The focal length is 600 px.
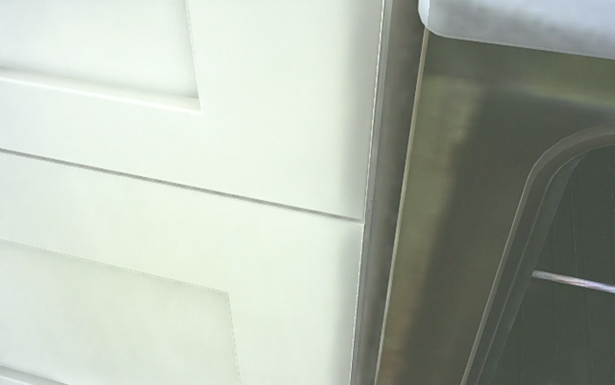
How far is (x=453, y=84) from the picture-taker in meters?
0.227

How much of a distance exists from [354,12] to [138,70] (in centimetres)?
9.4

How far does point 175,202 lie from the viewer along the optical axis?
0.267 metres

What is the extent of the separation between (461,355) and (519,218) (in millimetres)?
112

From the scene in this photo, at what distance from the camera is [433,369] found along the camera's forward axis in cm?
34.8

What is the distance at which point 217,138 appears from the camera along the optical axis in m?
0.235

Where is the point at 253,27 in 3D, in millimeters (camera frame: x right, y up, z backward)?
(-18, 54, -198)

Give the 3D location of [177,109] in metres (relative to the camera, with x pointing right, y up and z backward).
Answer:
(-0.050, 0.032, -0.231)

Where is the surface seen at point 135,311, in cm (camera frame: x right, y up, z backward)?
(-10.0, -6.9, -35.3)

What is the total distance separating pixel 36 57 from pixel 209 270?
121 mm

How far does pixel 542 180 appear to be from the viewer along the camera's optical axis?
23.6 centimetres

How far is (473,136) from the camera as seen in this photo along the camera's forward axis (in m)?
0.239

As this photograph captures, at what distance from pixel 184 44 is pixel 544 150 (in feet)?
0.468

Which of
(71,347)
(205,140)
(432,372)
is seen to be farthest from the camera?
(71,347)

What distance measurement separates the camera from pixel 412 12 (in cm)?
29.0

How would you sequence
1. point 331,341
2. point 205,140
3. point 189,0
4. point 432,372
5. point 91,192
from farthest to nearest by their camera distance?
1. point 432,372
2. point 331,341
3. point 91,192
4. point 205,140
5. point 189,0

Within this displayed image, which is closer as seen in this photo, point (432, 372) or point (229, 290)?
point (229, 290)

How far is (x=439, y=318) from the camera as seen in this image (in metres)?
0.317

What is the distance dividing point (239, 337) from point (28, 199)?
12.8 centimetres

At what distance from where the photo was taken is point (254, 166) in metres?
0.239

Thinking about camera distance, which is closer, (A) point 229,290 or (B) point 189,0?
(B) point 189,0
